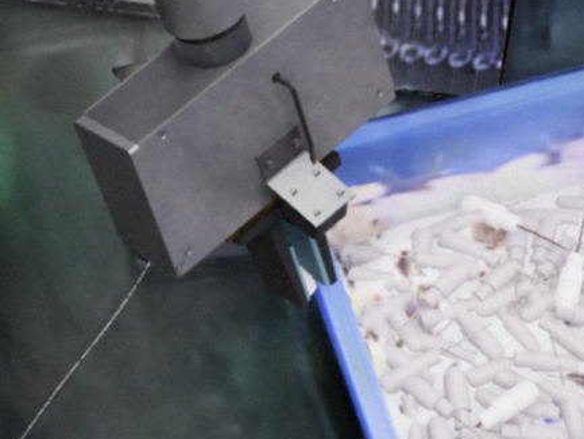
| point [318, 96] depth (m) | 1.5 |
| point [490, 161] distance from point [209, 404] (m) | 0.2 |
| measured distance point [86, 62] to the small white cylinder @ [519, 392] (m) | 0.3 |
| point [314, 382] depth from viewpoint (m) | 1.7 |
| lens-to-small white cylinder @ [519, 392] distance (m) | 1.6 |
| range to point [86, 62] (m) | 1.8 |
